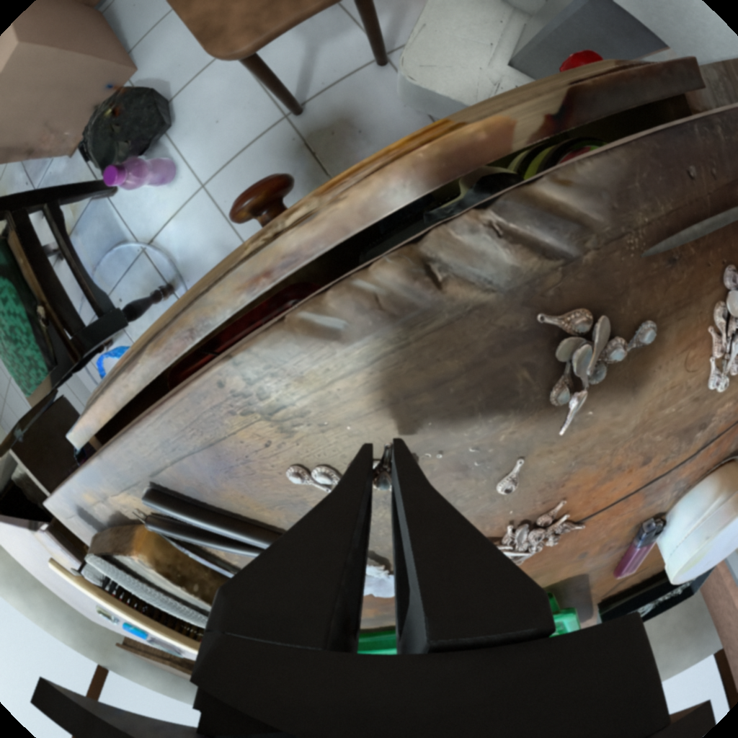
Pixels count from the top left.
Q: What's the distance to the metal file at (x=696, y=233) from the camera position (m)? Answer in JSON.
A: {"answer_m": 0.079}
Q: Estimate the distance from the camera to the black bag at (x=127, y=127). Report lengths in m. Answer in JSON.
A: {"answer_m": 0.589}
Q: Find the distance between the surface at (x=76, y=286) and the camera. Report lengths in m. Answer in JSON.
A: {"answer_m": 0.946}
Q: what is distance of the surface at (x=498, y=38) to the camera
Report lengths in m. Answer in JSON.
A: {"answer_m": 0.395}
